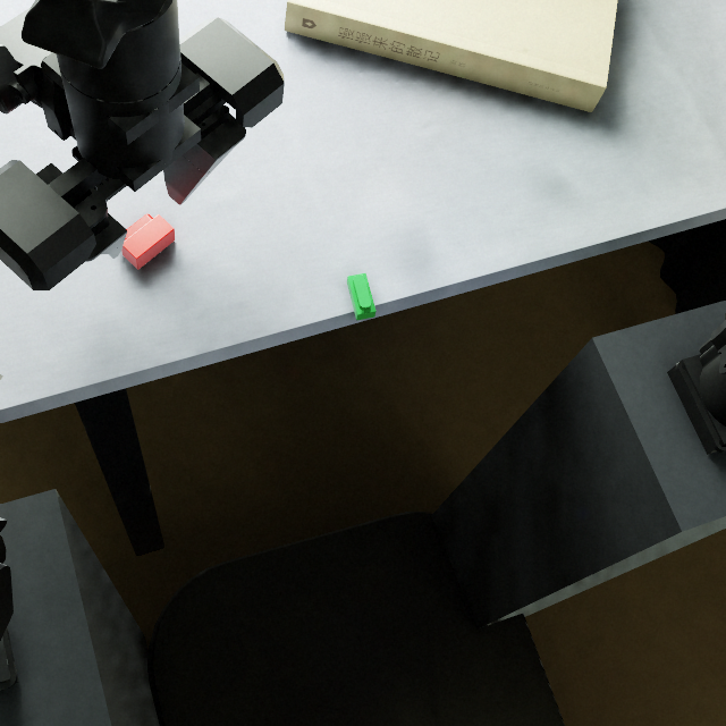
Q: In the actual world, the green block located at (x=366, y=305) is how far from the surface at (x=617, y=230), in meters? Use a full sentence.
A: The green block located at (x=366, y=305) and the surface at (x=617, y=230) sit about 0.202 m from each other.
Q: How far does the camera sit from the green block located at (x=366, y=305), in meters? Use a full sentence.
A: Seen from the camera, the green block located at (x=366, y=305) lies at a depth of 0.599 m.
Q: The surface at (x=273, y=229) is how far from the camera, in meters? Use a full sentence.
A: The camera sees the surface at (x=273, y=229) at a depth of 0.626 m.
